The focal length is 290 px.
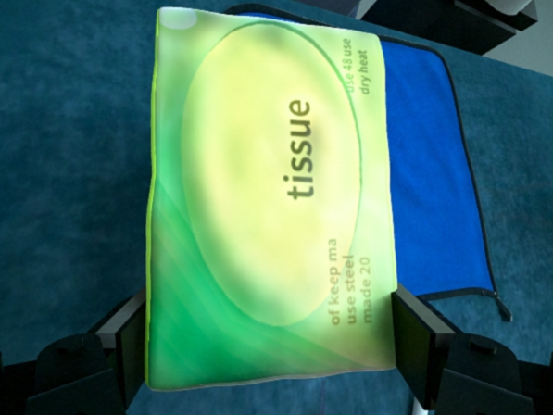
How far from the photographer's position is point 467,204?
1.114 feet

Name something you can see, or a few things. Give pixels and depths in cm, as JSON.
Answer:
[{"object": "green tissue pack", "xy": [297, 219], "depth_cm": 9.6}]

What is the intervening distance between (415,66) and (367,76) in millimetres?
286

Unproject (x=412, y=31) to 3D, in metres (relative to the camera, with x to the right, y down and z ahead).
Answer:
(0.219, -0.282, 0.468)

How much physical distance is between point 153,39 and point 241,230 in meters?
0.211

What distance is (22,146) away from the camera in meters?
0.179

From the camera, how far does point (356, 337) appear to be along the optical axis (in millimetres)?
93

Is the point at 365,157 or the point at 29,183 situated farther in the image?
the point at 29,183

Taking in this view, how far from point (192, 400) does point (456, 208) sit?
12.55 inches

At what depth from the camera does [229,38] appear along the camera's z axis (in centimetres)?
10.8

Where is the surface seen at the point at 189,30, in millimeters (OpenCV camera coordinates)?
(-33, -66, 107)

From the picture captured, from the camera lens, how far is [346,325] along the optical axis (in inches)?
3.65

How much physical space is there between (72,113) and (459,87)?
0.424 m

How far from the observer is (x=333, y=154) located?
0.345 ft

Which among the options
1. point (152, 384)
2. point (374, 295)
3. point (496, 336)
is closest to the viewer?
point (152, 384)

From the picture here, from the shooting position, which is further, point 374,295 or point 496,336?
point 496,336

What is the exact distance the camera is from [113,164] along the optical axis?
0.650 ft

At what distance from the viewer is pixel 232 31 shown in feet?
0.360
